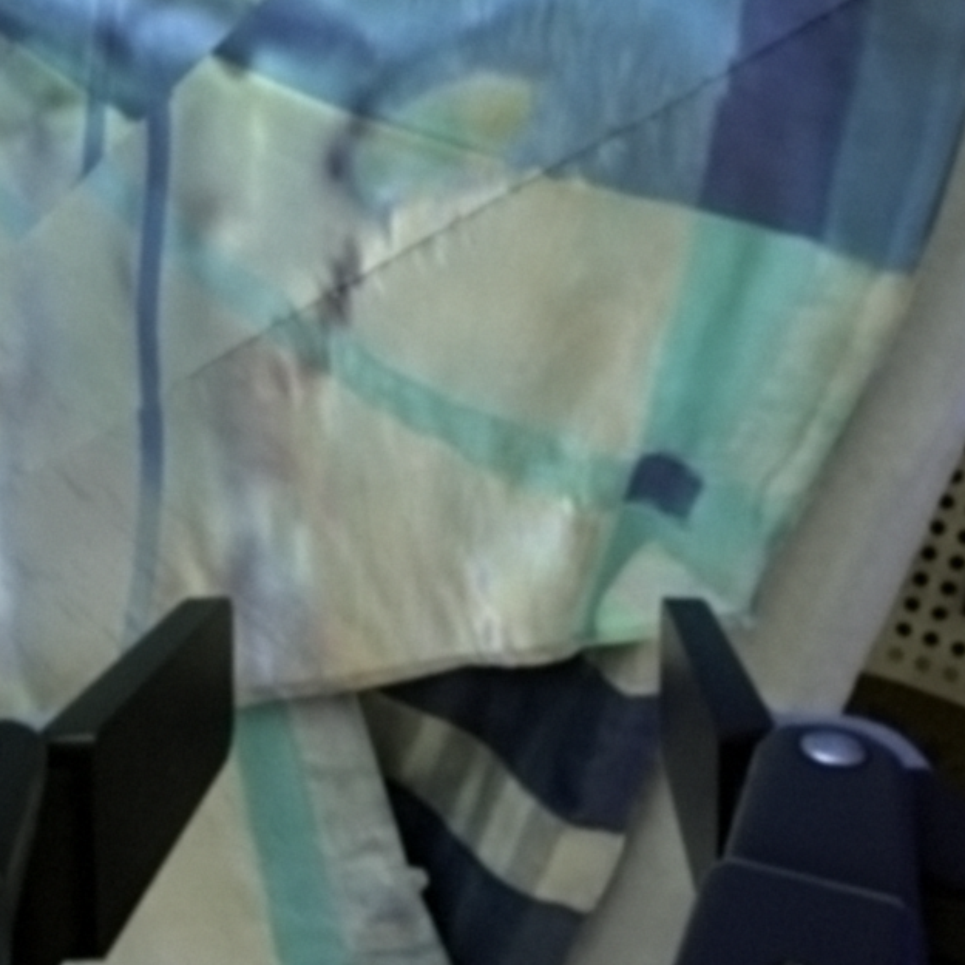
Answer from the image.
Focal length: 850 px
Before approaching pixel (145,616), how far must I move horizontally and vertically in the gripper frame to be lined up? Left 9.8 cm, down 4.1 cm
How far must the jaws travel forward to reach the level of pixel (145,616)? 12.6 cm
